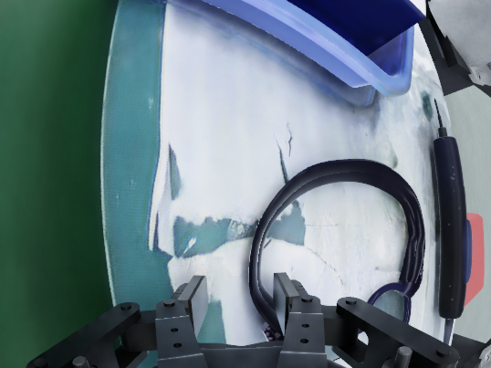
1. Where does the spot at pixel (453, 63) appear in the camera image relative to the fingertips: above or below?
above
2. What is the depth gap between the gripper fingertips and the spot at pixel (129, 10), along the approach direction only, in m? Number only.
0.021
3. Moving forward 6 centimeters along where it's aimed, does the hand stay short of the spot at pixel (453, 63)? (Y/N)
Y
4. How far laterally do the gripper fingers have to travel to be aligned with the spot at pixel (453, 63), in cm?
right 29.9
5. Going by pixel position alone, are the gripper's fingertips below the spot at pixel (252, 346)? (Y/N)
N
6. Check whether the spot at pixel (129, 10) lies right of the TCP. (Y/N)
N
